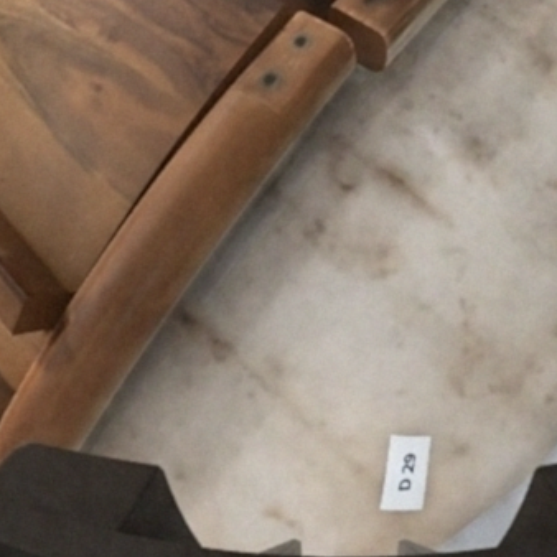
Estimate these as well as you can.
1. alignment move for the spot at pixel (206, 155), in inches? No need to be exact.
2 in to the left; 5 in up
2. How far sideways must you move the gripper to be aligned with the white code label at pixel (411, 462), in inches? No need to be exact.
1 in to the right
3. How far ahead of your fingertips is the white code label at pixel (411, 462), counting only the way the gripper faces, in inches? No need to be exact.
about 3 in
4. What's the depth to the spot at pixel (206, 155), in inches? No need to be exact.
about 8 in
